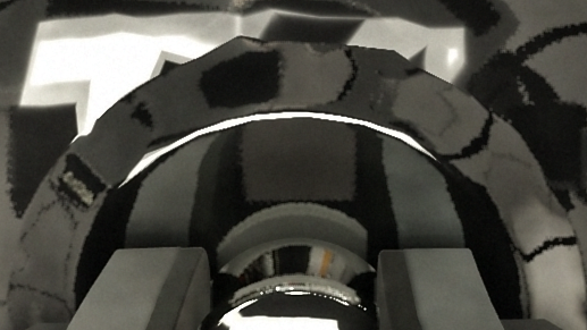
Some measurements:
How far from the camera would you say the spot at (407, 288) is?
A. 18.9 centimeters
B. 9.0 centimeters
B.
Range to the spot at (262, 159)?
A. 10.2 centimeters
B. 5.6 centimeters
A.
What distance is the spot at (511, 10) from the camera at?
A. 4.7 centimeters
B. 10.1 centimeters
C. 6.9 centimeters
B.
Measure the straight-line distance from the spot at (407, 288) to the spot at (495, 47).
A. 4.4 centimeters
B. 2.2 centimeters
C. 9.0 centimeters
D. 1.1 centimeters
B.
